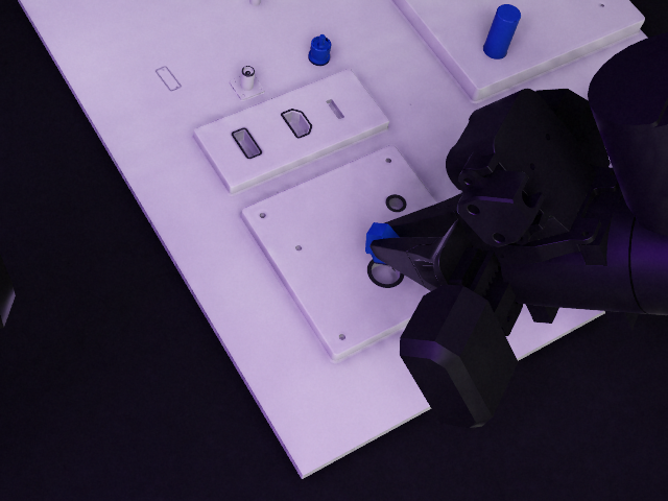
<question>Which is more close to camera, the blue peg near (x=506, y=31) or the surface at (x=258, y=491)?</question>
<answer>The surface at (x=258, y=491).</answer>
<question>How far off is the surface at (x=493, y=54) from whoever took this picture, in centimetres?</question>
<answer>70.0 cm.</answer>
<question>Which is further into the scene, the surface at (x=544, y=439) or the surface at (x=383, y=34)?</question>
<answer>The surface at (x=383, y=34).</answer>
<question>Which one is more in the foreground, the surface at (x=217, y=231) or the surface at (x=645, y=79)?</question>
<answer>The surface at (x=645, y=79).</answer>
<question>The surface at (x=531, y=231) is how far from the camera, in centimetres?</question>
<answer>46.2 cm.</answer>
